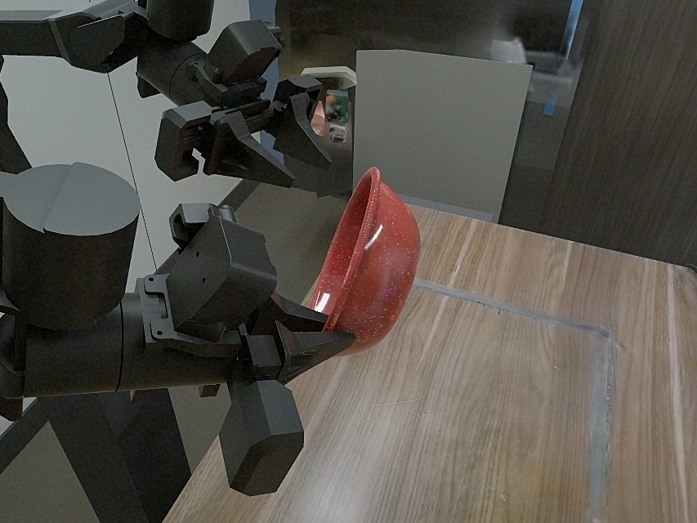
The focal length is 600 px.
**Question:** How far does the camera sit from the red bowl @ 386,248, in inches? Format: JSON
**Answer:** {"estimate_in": 16.2}

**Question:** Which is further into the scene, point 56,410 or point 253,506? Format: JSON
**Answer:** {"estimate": "point 56,410"}

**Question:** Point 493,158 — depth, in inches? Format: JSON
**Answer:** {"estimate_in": 89.7}

